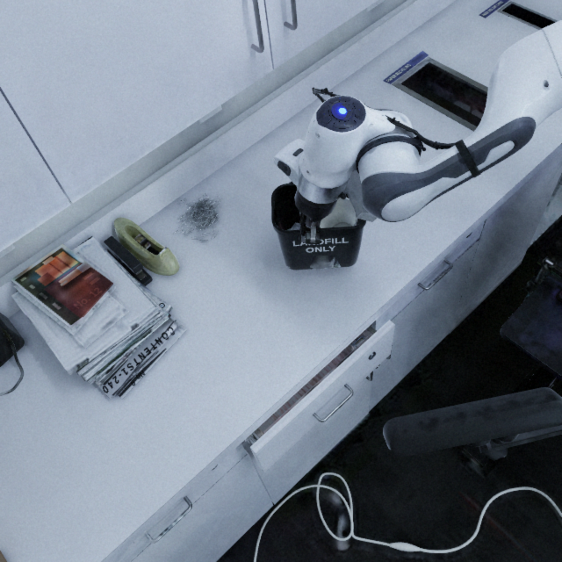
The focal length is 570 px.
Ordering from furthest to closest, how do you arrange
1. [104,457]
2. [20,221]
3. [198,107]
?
[104,457] → [198,107] → [20,221]

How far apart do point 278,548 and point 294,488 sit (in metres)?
0.187

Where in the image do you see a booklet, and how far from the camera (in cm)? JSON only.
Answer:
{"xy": [55, 271], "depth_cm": 126.7}

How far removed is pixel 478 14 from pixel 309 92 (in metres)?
0.644

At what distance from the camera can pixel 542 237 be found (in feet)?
7.629

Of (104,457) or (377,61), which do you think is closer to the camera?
(104,457)

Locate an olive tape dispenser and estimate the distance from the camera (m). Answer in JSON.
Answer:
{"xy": [163, 261], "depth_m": 1.317}

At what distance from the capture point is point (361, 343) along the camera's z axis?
1295 mm

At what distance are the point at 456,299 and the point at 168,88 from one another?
1.217m

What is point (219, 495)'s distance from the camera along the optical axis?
4.427 ft

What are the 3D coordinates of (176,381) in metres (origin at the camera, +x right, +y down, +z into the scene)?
(-0.222, 0.213, 1.207)

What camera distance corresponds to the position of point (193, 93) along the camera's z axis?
36.30 inches

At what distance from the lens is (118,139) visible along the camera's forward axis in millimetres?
873

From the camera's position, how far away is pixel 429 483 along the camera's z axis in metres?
1.853

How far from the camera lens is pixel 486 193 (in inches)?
55.05

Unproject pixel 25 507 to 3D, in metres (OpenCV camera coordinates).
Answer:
(-0.491, 0.435, 1.096)

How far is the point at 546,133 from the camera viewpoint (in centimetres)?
148.6

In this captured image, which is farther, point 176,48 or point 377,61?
point 377,61

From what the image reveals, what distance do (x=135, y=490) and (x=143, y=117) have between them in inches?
27.21

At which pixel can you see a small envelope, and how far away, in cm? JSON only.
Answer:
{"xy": [115, 312], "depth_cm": 120.1}
